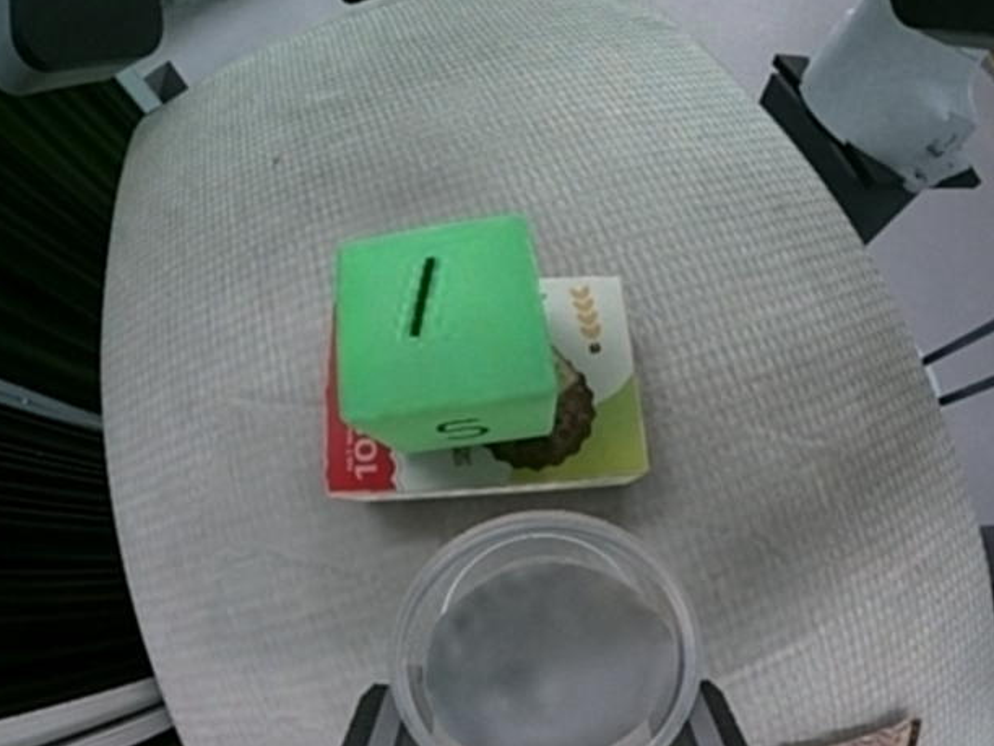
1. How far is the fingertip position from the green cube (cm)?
11.1 cm
